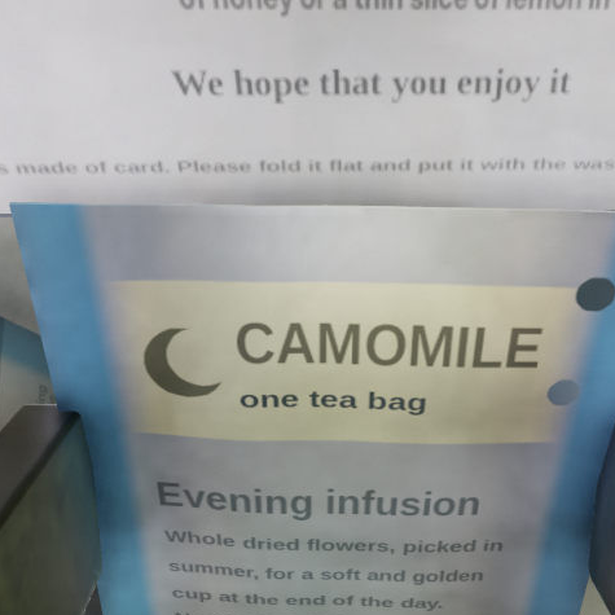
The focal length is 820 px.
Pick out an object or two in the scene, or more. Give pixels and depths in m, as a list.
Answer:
- tea sachet (306, 436): 0.088 m

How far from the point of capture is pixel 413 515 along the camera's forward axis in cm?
9.4

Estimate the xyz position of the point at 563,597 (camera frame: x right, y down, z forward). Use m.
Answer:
(0.033, 0.037, 0.102)

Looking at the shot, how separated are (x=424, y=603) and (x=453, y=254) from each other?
0.169 ft

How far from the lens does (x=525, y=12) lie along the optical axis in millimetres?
91

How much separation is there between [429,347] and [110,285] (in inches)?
1.23

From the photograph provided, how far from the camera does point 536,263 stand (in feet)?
0.25

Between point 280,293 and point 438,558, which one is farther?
point 438,558

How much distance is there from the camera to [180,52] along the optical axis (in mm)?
91

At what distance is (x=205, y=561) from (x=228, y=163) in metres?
0.05

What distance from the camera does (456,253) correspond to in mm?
75

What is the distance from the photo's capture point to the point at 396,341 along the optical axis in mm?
81

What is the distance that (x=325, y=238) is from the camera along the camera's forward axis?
0.07 m

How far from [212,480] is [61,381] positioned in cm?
2.0

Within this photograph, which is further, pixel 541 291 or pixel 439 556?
pixel 439 556

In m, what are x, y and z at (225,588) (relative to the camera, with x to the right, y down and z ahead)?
(-0.010, 0.036, 0.102)

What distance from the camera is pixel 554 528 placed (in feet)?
0.32
